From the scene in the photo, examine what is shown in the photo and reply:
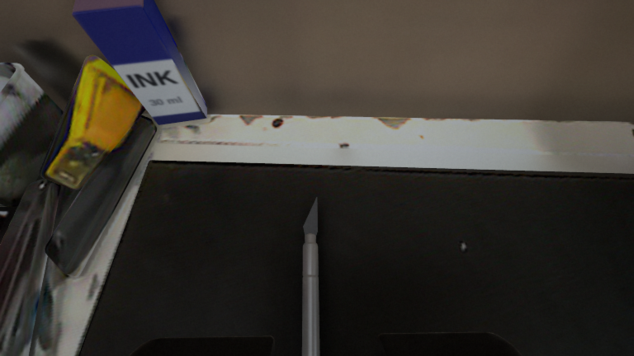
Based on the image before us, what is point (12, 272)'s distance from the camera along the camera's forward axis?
6.98 inches

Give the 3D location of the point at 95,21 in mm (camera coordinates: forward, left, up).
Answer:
(164, 121, 86)

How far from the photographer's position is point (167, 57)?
192 mm

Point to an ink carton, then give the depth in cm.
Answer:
(164, 98), 22.3 cm

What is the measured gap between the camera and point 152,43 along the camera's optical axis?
18.1 centimetres

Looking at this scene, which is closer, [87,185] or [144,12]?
[144,12]

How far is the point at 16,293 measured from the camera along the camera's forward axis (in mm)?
172

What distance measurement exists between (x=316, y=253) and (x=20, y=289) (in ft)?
0.56

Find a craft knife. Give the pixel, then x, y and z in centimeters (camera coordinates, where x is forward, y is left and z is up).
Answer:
(310, 258), at (15.9, 0.3, -4.3)

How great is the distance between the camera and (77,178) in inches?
7.77

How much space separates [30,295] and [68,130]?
3.94 inches

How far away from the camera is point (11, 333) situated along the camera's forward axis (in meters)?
0.16

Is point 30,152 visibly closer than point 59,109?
Yes

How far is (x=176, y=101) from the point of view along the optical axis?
0.23m

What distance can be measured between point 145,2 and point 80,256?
0.507 feet

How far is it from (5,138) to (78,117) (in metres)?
0.05

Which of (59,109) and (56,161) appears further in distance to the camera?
(59,109)

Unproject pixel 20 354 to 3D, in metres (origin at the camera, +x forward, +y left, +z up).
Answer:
(0.160, 0.157, -0.094)

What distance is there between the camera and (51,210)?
0.660 feet
